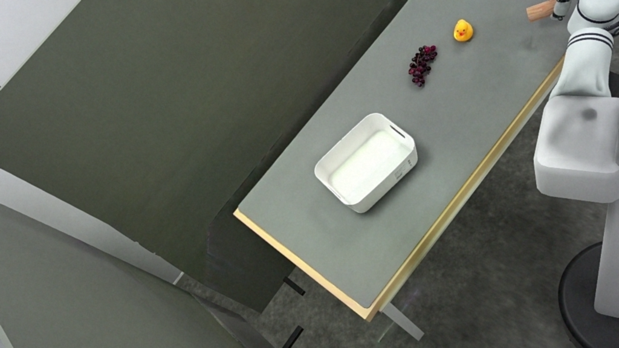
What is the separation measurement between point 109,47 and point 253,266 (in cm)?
118.4

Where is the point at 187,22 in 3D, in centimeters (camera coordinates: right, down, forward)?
(-36.4, -45.1, 151.4)

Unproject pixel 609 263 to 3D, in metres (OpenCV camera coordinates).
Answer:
(0.746, 0.223, 1.265)

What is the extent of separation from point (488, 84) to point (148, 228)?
121.9 cm

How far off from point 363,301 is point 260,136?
0.780 metres

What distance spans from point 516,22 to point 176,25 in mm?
1092

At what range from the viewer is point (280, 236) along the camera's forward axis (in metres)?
1.674

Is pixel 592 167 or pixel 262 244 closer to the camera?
pixel 592 167

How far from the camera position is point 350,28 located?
2.042 meters

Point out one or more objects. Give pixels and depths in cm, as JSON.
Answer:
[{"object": "white plastic bin", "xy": [344, 173], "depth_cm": 168.2}, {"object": "yellow rubber duck", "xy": [463, 34], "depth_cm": 170.5}]

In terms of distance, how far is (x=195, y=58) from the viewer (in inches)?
62.49

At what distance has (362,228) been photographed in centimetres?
156.4

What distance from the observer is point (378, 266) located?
1.485 meters

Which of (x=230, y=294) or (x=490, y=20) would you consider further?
(x=230, y=294)

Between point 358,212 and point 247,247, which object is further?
point 247,247

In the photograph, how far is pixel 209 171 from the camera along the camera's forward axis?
1828mm

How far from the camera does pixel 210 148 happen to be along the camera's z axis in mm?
1785

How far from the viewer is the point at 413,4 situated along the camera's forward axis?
1.907 metres
